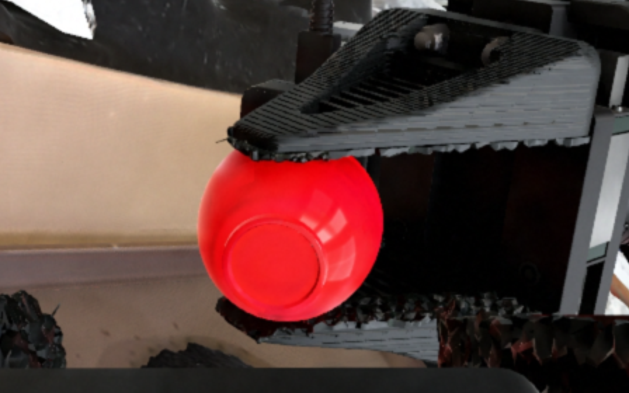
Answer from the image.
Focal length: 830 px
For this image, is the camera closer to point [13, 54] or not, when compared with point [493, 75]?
nope
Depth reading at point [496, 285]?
~8.6 inches
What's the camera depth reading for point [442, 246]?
~9.4 inches
